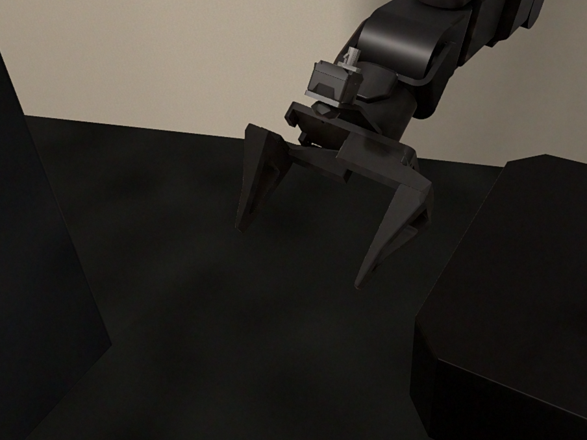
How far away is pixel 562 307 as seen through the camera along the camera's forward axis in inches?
38.94

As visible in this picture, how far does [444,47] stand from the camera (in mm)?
464

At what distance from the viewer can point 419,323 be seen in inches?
38.83

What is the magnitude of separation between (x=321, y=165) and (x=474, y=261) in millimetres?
663

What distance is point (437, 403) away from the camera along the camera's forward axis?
1.00 metres

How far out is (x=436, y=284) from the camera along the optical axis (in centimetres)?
104.7

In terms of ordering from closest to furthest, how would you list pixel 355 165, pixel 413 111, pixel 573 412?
1. pixel 355 165
2. pixel 413 111
3. pixel 573 412

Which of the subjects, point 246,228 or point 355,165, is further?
point 246,228

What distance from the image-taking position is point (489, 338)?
954 millimetres

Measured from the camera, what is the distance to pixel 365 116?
0.42 metres

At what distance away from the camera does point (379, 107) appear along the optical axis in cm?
45.5

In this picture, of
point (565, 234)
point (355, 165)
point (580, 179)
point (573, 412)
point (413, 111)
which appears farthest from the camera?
point (580, 179)

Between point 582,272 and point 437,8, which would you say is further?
point 582,272

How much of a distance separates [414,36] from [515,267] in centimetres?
70.3

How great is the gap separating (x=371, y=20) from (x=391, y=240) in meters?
0.17

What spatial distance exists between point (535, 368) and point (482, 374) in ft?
0.25

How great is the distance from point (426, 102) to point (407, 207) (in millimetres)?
100

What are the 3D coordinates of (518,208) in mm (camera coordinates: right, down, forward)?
(425, -22, 1183)

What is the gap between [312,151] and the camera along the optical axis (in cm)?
50.3

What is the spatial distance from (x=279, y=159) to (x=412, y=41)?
0.443 ft

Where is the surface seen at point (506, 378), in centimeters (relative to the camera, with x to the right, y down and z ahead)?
(30.4, 22.6, 89.7)

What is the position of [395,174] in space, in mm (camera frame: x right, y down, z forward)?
(70, -31, 431)

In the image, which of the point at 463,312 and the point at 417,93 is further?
the point at 463,312
